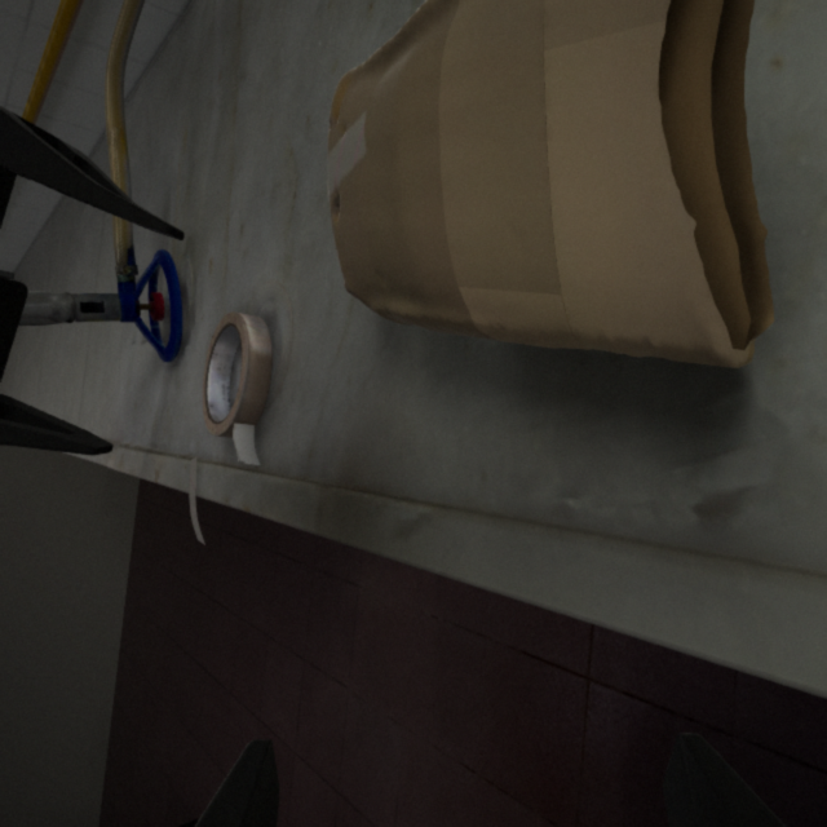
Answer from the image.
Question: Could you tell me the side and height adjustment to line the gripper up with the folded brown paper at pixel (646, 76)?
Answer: right 47 mm, up 84 mm

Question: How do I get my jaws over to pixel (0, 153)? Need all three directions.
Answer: left 159 mm, up 50 mm, forward 208 mm

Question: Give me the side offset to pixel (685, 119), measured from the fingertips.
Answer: right 60 mm

